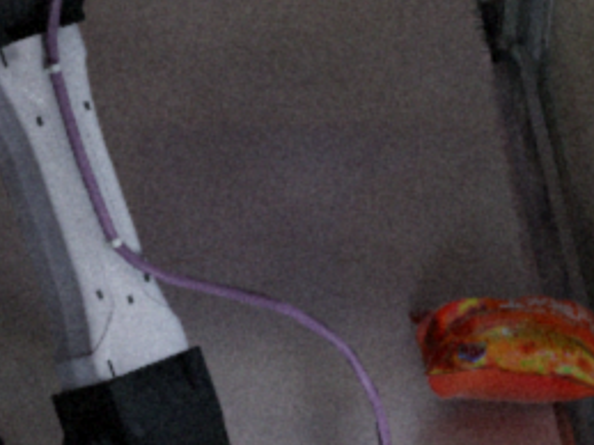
A string stretched from the surface at <191, 97> to the surface at <28, 86> would measure 2ft.
The depth of the surface at <232, 274> is 10ft.
The scene depth at the surface at <407, 340> is 9ft.
In the depth comparison of the surface at <191, 97> and the surface at <28, 86>, the closer one is the surface at <28, 86>.
The distance from the camera to the red-orange packet near <466, 363> is 9ft.
Seen from the camera, the surface at <441, 267> lies at a depth of 10ft.
Seen from the camera, the surface at <134, 354> lies at a depth of 8ft.
